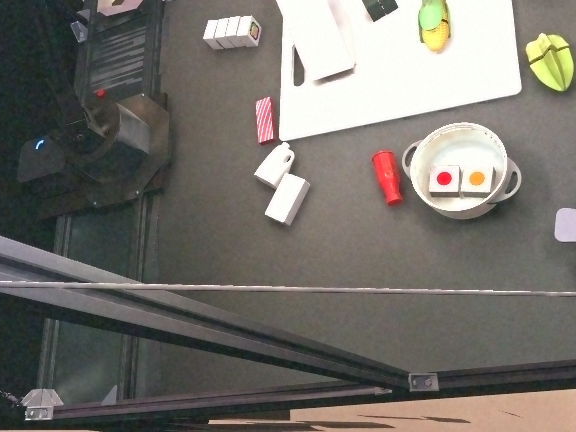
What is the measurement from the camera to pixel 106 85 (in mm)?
1139

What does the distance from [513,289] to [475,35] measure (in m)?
0.361

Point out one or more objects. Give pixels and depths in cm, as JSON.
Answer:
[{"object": "white toy jug", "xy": [267, 171], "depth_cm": 86.3}, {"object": "white toy pot", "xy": [446, 146], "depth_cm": 76.1}, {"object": "knife block", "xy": [325, 55], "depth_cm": 85.0}]

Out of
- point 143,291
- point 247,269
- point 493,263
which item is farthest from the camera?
point 247,269

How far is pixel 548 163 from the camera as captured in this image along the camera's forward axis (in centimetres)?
71.1

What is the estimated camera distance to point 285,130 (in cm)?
90.1

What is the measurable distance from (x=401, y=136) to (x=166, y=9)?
58.0 cm

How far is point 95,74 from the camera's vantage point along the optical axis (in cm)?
116.4

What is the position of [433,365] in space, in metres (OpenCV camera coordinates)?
(0.176, 0.181, 0.697)

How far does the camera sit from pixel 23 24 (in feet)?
3.605

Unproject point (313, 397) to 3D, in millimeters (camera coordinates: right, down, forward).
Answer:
(32, 229, 732)

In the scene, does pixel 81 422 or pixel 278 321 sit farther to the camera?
pixel 81 422

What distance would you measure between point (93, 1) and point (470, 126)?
0.887m

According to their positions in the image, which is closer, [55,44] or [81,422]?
[55,44]

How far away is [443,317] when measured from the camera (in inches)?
27.94

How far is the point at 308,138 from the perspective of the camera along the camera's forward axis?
885mm

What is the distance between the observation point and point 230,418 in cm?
129.9

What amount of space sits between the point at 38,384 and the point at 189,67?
0.592 metres
